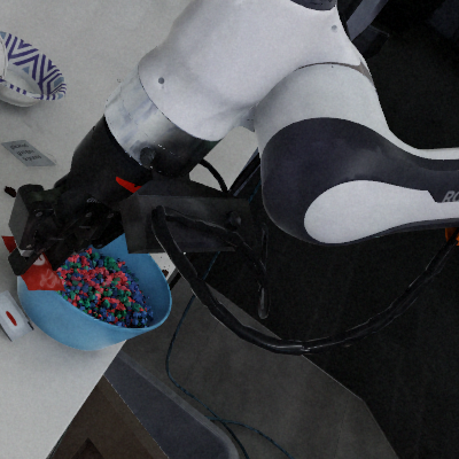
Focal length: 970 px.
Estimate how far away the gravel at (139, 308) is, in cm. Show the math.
True size ~ 3.7 cm
Opposite edges: (119, 302), (152, 313)
Size in pixels = sqrt((152 - 119)**2 + (313 - 302)**2) = 35 px
Distance = focal length * true size / size in pixels = 970 * 3.7 / 35 = 102.5 cm
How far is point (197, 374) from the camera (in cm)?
261.5
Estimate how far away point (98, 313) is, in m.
0.970
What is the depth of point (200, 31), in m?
0.677
